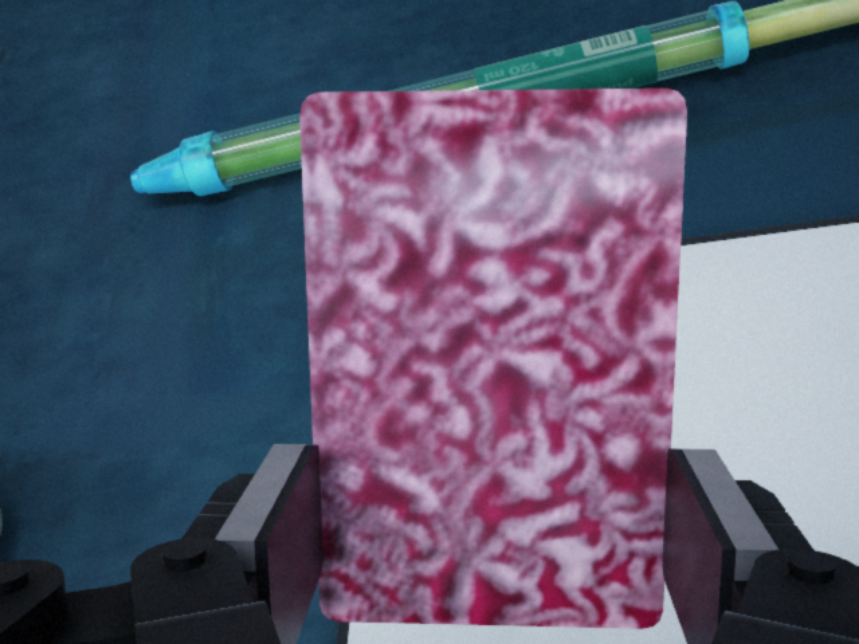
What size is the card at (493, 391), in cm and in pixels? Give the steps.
Real size ~ 8.5 cm
Opposite edges: (493, 90), (493, 624)
Size in pixels = 624 - 90 = 534 px
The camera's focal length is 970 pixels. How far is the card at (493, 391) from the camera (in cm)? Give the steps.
Depth = focal length * real size / size in pixels = 970 * 8.5 / 534 = 15.4 cm
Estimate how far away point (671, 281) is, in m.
0.14
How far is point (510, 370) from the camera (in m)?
0.15
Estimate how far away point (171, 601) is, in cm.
10.2
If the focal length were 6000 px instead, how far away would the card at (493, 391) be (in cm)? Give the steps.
Depth = focal length * real size / size in pixels = 6000 * 8.5 / 534 = 95.5 cm
